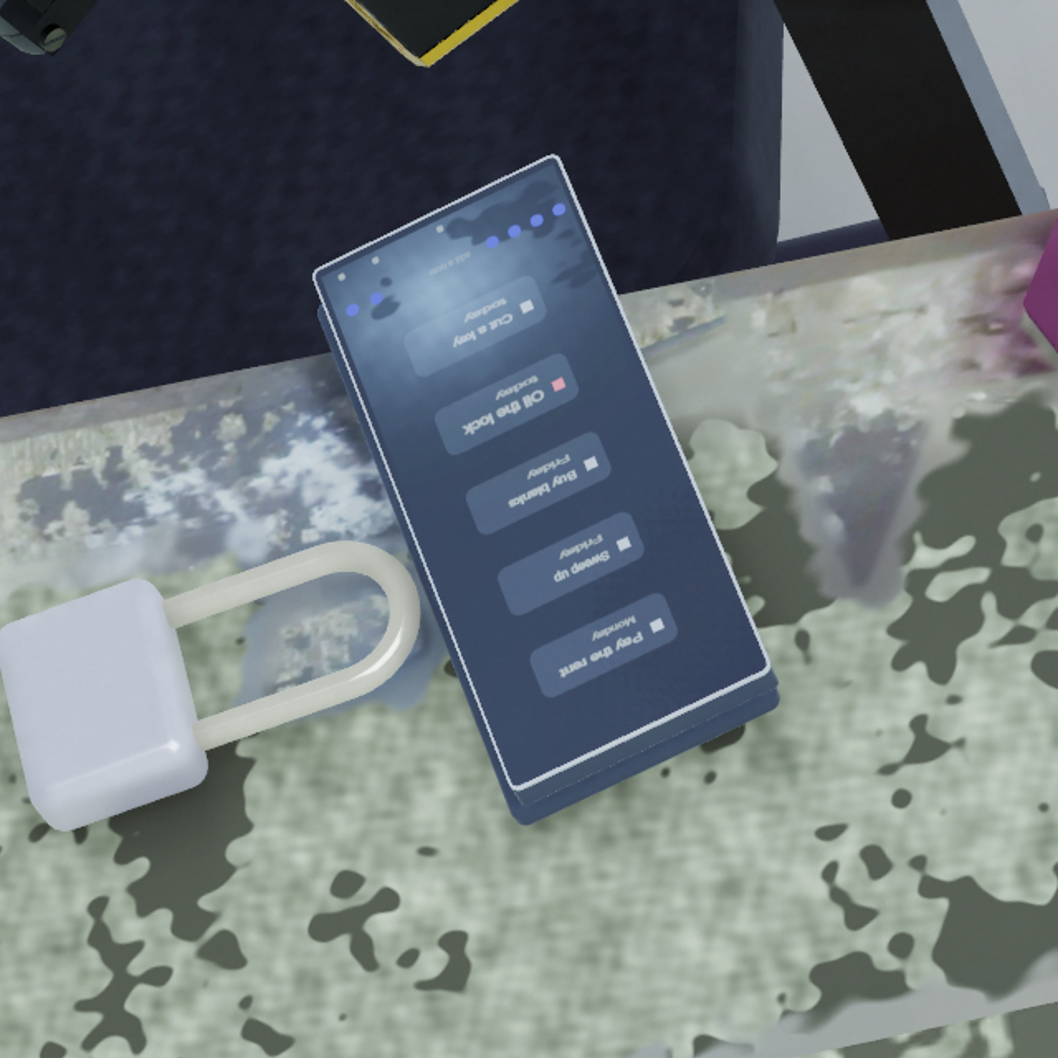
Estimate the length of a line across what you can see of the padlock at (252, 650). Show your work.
Actual size: about 11.2 cm
Edges: (15, 735), (417, 593)
Size in pixels = sqrt((417 - 15)^2 + (735 - 593)^2) = 426 px
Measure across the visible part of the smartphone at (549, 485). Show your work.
Actual size: about 7.5 cm
Edges: (407, 545), (675, 433)
Size in pixels = sqrt((675 - 407)^2 + (545 - 433)^2) = 290 px
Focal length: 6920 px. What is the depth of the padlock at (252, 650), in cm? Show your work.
Distance = focal length * actual size / size in pixels = 6920 * 11.2 / 426 = 181.9 cm
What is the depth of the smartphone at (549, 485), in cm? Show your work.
Distance = focal length * actual size / size in pixels = 6920 * 7.5 / 290 = 179.0 cm
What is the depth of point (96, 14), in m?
2.435
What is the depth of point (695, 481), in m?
1.774
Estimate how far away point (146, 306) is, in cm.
237.3
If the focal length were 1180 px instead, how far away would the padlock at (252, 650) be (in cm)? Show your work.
Distance = focal length * actual size / size in pixels = 1180 * 11.2 / 426 = 31.0 cm
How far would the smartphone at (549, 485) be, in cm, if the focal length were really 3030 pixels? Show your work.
Distance = focal length * actual size / size in pixels = 3030 * 7.5 / 290 = 78.4 cm
